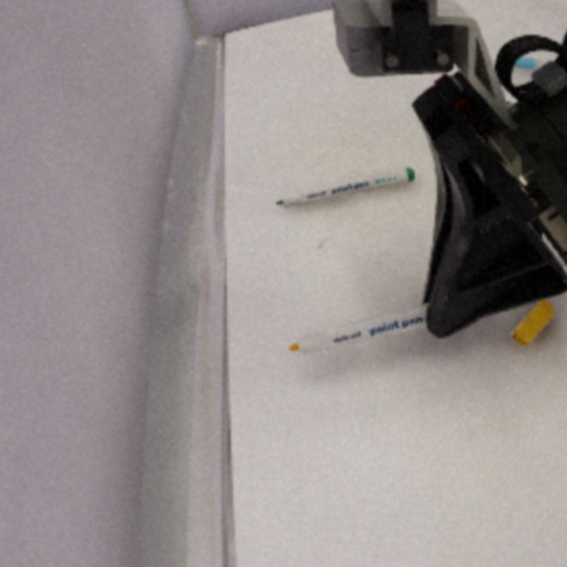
What's the camera's distance to point column 186, row 95?
[A] 63.7in [B] 43.2in [C] 29.3in
C
Is the camera closer to point column 458, row 128 than to the white paint pen at column 318, row 339?
[A] Yes [B] No
A
How far is it from point column 458, row 128 over to the white paint pen at column 318, row 339?
[A] 10.2in [B] 5.5in
B
Relative to point column 475, row 254, how far back does point column 180, row 184 sit?
[A] 11.7in [B] 4.1in [C] 6.9in [D] 19.8in
A
How far away does point column 413, row 425 sit from the point where this was shot?
[A] 12.2in [B] 58.2in [C] 5.6in [D] 26.6in
A
Estimate the camera's range to point column 380, row 149.
[A] 36.3in [B] 20.5in
B
